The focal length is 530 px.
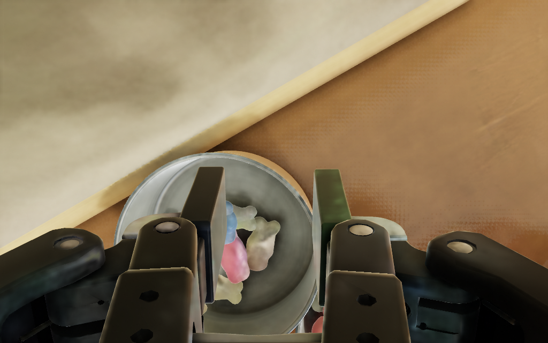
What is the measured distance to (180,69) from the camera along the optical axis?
0.473 feet

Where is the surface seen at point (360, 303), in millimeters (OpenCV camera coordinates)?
(13, 20, 78)

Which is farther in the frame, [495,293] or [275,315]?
[275,315]

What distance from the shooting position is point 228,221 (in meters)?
0.23

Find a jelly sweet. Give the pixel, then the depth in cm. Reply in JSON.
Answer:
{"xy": [259, 247], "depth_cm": 23.9}

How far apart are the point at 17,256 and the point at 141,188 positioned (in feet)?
0.38

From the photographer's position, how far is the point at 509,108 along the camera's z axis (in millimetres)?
246

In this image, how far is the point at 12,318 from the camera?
0.10 m

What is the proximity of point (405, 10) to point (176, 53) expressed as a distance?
10.5 centimetres

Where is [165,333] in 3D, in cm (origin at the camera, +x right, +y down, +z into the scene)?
(-1.4, 2.1, 7.0)

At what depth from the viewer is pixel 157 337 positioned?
0.07 meters

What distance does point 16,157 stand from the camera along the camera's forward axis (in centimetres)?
14.2

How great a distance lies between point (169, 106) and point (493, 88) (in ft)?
0.52

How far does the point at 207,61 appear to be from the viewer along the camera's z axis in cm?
14.8

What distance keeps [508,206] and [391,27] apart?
100 mm

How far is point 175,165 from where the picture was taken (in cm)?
21.3

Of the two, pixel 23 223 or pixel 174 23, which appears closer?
pixel 174 23

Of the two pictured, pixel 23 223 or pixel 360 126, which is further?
pixel 360 126
